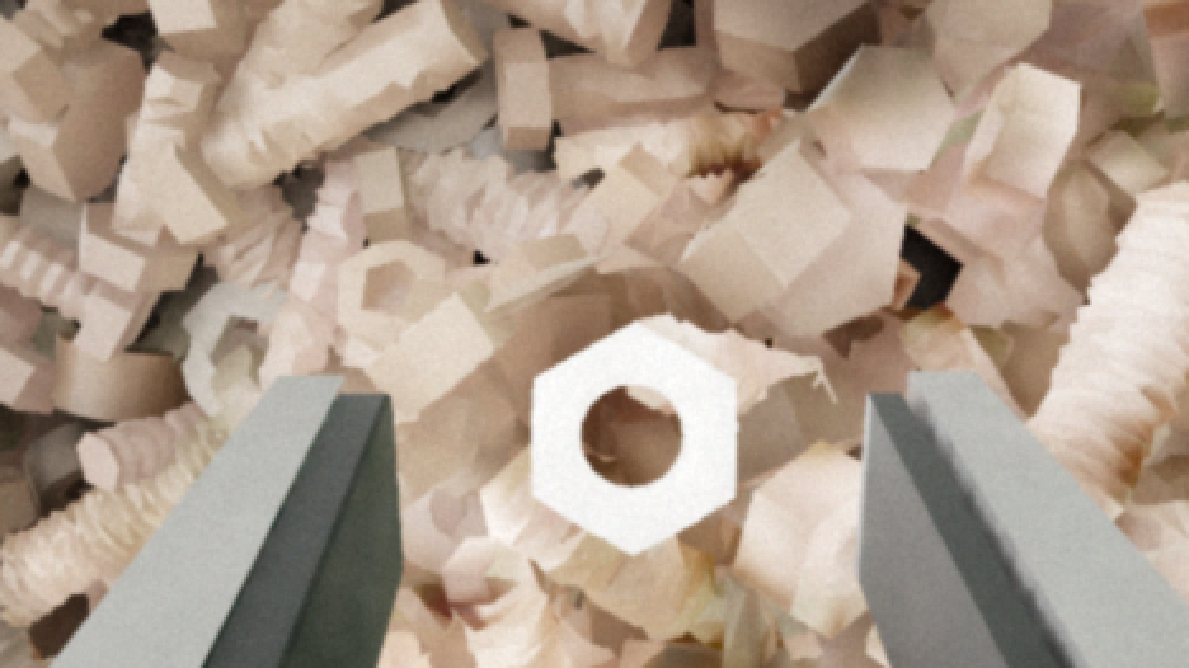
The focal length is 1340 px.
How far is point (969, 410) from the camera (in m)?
0.075
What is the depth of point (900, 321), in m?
0.118
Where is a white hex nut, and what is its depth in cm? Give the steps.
Position in the image: (677, 491)
Edge pixels: (633, 322), (633, 555)
Apparent size = 555 − 322 = 233 px
Real size ≈ 1.5 cm
Depth = focal length × real size / apparent size = 1340 × 1.5 / 233 = 8.6 cm
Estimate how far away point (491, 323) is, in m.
0.097
